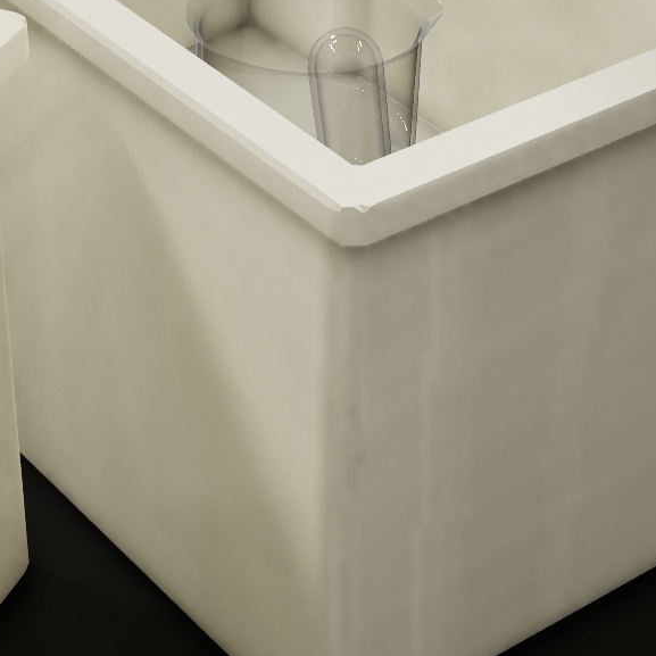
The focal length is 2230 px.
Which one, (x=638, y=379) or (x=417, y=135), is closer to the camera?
(x=638, y=379)

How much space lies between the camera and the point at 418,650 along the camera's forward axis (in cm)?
38.3

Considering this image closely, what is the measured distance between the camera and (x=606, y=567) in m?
0.408

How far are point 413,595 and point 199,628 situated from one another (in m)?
0.052

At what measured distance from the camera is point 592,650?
0.404 metres

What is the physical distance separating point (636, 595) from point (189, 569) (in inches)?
3.33

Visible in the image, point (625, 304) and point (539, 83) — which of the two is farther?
point (539, 83)

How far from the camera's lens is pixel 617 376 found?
0.380 meters

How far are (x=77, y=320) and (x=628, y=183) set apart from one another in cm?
10.5

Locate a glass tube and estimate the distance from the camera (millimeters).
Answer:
[335, 65], 306 millimeters

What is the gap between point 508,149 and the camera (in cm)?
32.2

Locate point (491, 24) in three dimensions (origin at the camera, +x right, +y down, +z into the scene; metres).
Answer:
(0.038, -0.070, 0.511)

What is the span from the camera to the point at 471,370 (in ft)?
1.157

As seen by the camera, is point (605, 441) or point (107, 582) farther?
point (107, 582)

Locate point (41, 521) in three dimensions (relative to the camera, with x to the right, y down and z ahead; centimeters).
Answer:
(-5.5, 3.7, 43.0)

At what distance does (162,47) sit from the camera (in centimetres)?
34.5

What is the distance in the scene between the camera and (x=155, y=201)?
35.9cm

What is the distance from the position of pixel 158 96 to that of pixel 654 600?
0.473 feet
